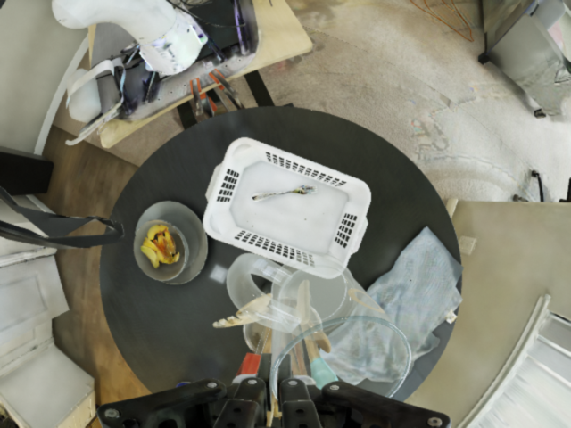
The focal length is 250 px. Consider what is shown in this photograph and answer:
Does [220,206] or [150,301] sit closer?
[220,206]

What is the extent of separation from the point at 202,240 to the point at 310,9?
1.607 metres

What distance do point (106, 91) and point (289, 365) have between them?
83.3cm

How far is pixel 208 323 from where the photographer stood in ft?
1.885

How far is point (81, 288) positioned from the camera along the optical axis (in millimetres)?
1356

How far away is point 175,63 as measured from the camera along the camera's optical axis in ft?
1.641

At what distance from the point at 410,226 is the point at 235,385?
0.568m

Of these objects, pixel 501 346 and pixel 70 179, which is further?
pixel 70 179

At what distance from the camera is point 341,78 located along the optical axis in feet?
4.170

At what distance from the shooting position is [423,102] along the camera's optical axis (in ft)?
4.174

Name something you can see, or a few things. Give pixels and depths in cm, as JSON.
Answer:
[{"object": "dark gray bowl", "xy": [144, 261], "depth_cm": 51.4}, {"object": "white basket", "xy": [290, 218], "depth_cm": 55.7}, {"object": "silver utensil", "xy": [265, 195], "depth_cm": 54.8}]

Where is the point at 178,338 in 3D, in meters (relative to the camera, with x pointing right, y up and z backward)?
(-0.291, -0.340, -0.578)

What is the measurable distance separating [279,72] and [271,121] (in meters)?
0.941

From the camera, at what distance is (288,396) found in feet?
0.275

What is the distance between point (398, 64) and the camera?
4.135 feet

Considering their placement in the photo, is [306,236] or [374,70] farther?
[374,70]

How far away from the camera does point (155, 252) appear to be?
53.0cm

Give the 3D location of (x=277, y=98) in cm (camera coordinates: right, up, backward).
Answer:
(-4.2, 64.2, -128.1)
